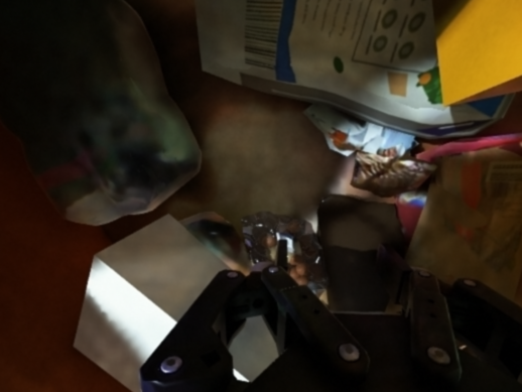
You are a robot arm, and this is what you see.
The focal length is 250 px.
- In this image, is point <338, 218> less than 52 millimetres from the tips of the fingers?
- yes
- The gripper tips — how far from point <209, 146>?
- Point <209, 146> sits 117 millimetres from the gripper's fingertips.
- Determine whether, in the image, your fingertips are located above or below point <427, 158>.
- The fingertips appear below point <427, 158> in the image.
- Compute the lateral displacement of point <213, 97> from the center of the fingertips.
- The TCP must translate sideways to align with point <213, 97>, by 80 millimetres to the left.
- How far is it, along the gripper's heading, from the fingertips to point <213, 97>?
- Moving straight along its axis, the tool tip reaches the level of point <213, 97> after 39 millimetres.
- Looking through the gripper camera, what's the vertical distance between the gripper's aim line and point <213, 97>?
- From the hand camera's perspective, point <213, 97> is offset from the gripper centerline by 100 millimetres up.
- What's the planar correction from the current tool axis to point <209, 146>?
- To center point <209, 146> on the tool axis, the gripper moves 87 millimetres to the left and 67 millimetres up.
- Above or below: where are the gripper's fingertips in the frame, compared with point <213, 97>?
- The gripper's fingertips appear below point <213, 97> in the frame.
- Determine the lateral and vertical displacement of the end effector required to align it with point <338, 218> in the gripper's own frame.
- The sideways and vertical offset from the gripper's axis to point <338, 218> is 5 millimetres to the right and 22 millimetres up.
